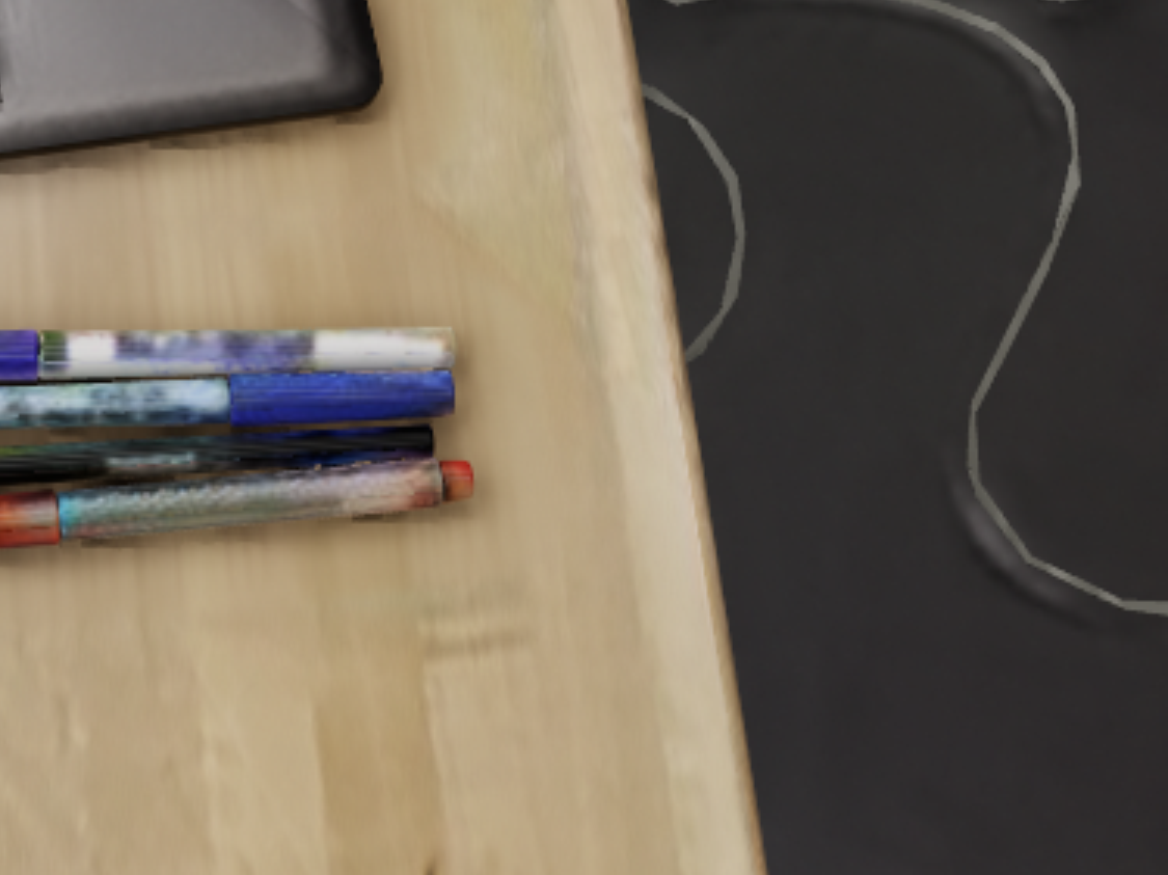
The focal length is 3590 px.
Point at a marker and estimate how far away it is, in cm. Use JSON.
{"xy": [172, 509], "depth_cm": 83.5}
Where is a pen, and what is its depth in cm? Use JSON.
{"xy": [390, 350], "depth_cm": 85.9}
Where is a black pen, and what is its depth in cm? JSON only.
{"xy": [194, 456], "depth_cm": 84.5}
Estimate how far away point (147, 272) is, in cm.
87.6
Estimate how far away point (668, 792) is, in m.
0.82
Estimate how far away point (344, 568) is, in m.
0.84
